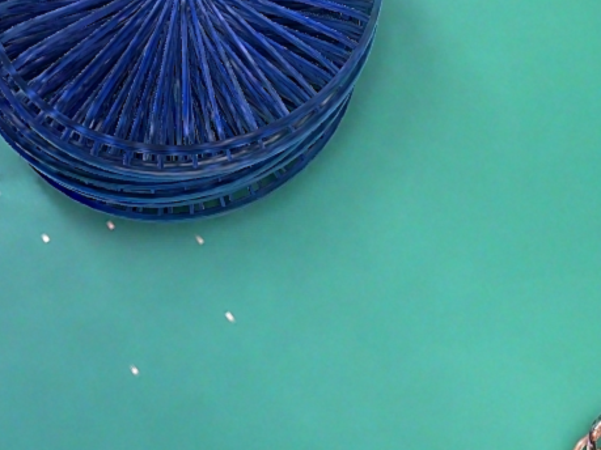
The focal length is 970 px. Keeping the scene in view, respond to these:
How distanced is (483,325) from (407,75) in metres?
0.108

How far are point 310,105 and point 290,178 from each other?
0.137 feet

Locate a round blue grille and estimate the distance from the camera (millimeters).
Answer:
(128, 211), 373 millimeters

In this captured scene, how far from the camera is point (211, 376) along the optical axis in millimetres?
356

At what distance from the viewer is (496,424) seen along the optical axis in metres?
0.343

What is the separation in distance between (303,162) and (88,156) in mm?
81

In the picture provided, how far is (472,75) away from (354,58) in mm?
70

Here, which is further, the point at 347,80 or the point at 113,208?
the point at 113,208

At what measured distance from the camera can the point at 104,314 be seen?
0.367 meters

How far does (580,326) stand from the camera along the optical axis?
0.354 m

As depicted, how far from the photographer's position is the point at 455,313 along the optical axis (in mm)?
359

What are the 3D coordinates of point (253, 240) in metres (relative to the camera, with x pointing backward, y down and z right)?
(-0.374, 0.006, -0.018)

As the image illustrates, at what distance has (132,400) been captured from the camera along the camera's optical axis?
13.94 inches

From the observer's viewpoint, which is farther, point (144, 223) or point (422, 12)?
point (422, 12)

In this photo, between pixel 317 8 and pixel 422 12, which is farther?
pixel 422 12

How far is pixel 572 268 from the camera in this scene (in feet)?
1.190

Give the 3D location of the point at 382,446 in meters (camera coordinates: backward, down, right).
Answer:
(-0.343, 0.079, 0.029)

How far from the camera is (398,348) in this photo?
1.166 feet
